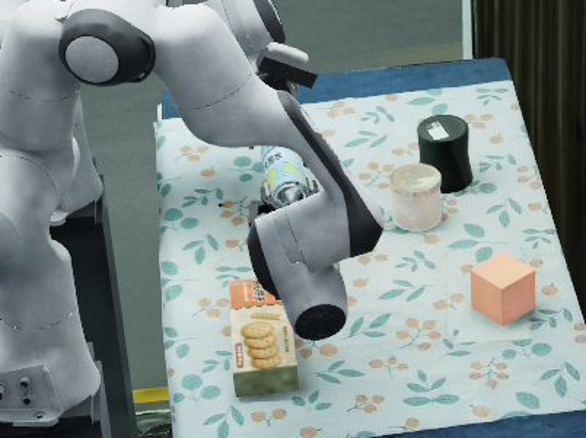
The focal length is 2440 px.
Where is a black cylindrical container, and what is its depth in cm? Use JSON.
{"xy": [445, 134], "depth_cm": 384.0}
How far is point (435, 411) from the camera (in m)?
3.415
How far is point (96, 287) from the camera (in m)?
3.906
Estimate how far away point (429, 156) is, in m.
3.849
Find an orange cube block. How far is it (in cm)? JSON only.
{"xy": [502, 284], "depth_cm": 354.7}
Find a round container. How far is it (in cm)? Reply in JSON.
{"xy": [417, 217], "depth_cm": 377.3}
